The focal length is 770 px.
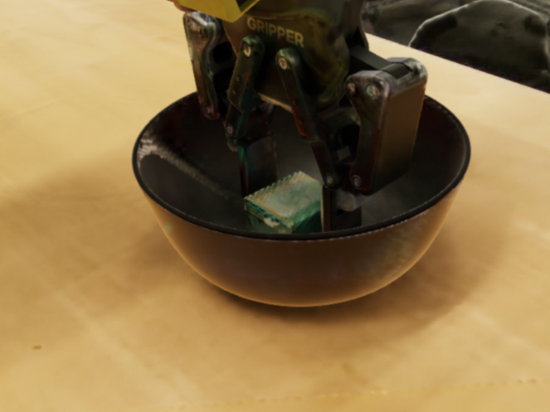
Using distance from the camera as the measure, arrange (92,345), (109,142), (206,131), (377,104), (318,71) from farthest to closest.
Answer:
(109,142) > (206,131) > (92,345) > (318,71) > (377,104)

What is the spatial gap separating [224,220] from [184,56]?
0.878ft

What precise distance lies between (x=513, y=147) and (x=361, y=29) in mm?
213

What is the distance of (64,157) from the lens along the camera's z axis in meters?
0.524

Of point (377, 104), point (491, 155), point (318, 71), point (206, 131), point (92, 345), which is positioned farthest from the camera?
point (491, 155)

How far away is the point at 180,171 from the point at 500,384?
0.672ft

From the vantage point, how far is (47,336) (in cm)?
37.5

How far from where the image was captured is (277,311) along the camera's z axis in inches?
15.03

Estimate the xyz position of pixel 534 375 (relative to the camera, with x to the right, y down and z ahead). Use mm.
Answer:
(113, 73, 339)

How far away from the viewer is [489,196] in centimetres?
45.7

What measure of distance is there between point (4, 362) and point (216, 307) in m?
0.103

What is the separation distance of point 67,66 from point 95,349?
0.361 meters

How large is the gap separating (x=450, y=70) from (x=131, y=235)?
11.94 inches

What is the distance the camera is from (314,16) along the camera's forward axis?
31.7 centimetres

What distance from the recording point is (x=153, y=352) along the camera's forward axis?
362 millimetres

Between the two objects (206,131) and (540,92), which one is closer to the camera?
(206,131)

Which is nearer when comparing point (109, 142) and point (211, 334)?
point (211, 334)

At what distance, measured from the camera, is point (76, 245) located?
1.433 feet

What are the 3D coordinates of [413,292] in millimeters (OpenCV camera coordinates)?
(69, 43, 389)

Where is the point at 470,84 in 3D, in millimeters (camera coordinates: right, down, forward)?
(148, -92, 586)

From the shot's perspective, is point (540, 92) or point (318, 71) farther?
point (540, 92)

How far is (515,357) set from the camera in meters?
0.348

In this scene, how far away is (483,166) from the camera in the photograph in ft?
1.597
